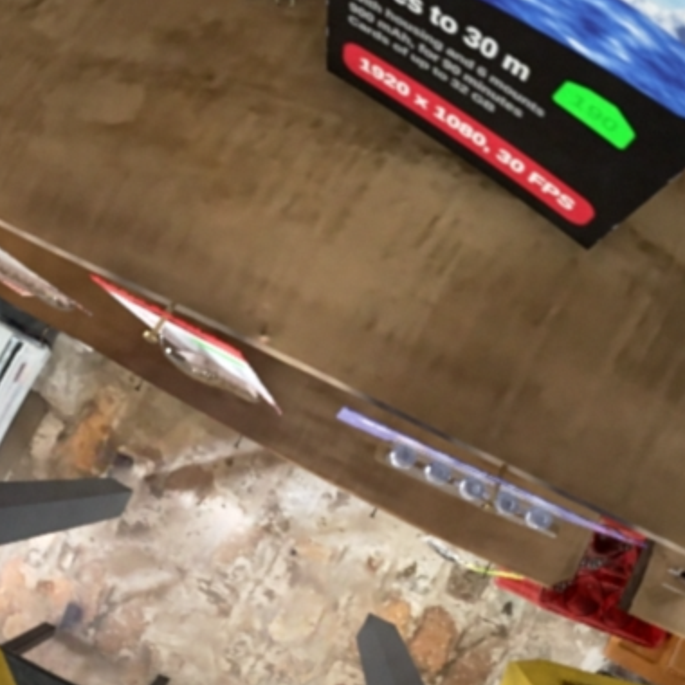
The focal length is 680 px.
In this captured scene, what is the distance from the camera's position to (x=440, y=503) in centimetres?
58.1

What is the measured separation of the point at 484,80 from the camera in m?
0.161

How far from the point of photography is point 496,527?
0.580 m

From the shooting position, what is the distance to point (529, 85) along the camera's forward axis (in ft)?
0.495

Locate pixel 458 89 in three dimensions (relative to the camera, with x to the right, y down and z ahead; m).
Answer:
(0.032, -0.068, 0.171)

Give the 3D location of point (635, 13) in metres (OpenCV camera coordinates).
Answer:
(0.056, -0.062, 0.109)

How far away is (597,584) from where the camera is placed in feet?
5.394

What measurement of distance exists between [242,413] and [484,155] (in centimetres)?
43.1

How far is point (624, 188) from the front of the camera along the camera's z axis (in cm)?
16.0

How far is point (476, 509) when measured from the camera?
0.582 metres

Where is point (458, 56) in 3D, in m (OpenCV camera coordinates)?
(0.030, -0.072, 0.159)

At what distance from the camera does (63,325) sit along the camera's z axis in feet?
1.939

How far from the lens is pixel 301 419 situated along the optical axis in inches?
23.08
